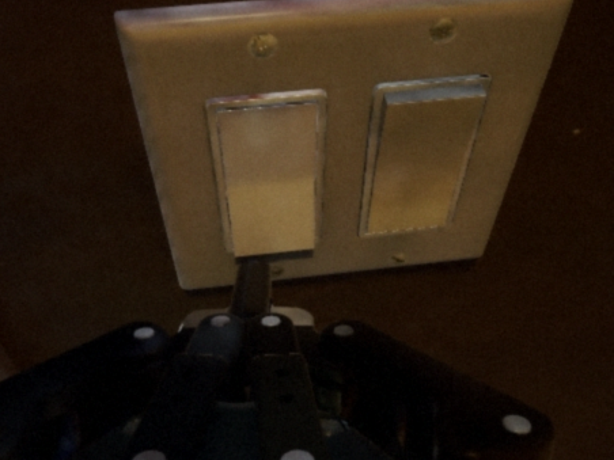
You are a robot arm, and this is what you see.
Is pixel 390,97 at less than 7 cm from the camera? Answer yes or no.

No

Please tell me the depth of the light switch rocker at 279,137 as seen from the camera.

18.5 cm

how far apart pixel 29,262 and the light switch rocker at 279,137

10.3 cm

